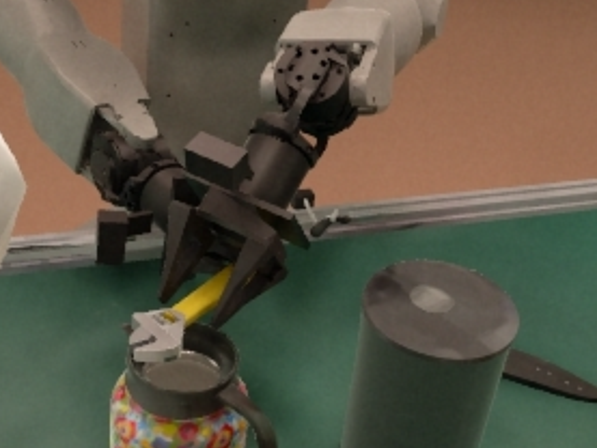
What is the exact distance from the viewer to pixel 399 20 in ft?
3.522

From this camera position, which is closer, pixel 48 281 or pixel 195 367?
pixel 195 367

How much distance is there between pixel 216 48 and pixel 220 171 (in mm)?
467

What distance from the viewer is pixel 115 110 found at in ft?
3.437

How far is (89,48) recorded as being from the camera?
111.1cm

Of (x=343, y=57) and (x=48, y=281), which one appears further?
(x=48, y=281)

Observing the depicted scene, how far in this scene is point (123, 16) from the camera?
131.3 cm

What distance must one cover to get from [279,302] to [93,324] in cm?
19.7

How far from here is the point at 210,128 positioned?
1.284 m

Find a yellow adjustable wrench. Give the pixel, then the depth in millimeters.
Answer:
(149,345), 796 millimeters

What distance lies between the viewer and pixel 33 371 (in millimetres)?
1035

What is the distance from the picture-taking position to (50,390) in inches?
40.00

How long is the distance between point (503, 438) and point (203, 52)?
0.539m

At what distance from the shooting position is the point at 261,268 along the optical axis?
33.89 inches

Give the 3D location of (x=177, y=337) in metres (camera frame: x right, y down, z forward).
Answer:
(-0.090, 0.085, 0.811)

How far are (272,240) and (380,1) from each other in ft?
1.149

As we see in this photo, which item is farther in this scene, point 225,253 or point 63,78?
point 63,78

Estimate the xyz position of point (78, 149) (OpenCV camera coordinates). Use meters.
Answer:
(-0.218, -0.074, 1.078)
